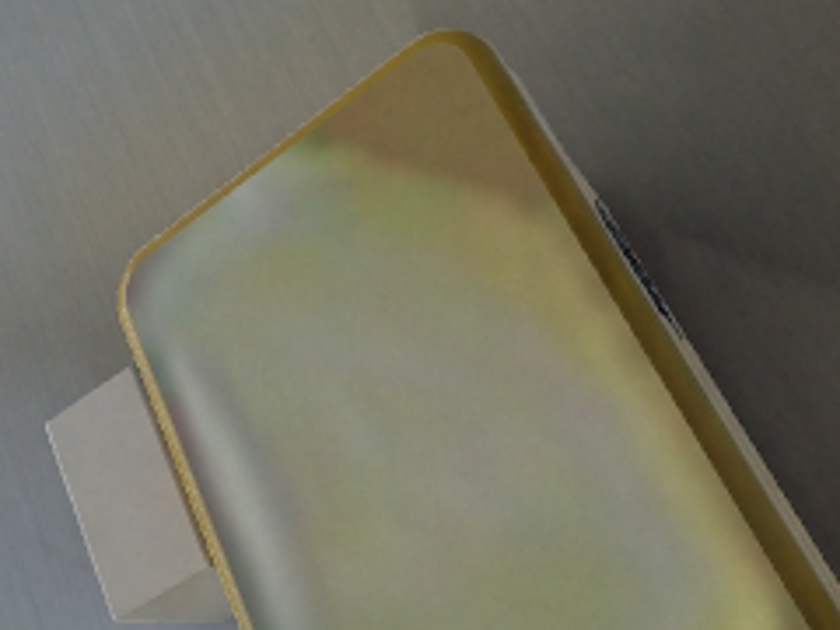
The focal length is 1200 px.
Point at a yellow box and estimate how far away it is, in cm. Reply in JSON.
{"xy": [397, 519], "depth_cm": 33.0}
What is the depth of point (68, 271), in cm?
61.6
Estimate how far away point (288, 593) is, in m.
0.34
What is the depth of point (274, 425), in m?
0.35
